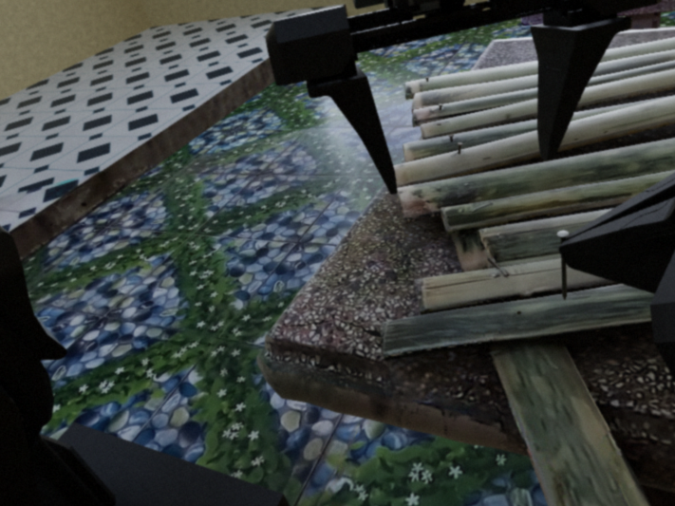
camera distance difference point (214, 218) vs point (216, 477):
154.4 cm
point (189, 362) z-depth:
123.4 cm
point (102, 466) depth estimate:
27.9 cm
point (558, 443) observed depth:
21.6 cm
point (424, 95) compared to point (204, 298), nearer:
point (424, 95)
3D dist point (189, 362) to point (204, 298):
23.4 cm
